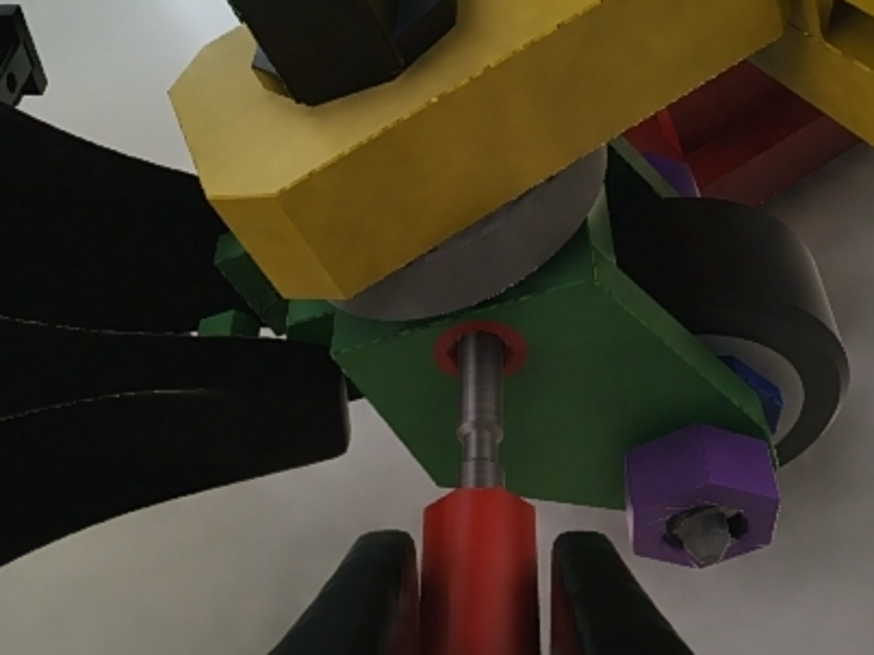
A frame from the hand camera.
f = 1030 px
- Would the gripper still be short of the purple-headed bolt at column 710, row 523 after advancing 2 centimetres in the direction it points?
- yep
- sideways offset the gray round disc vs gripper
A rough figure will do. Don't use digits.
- one centimetre right
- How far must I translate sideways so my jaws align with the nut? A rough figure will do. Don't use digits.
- three centimetres right
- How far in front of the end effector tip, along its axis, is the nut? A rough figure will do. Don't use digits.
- three centimetres
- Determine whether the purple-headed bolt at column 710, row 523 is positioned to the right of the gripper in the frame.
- yep
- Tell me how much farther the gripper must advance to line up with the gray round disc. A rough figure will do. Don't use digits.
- three centimetres
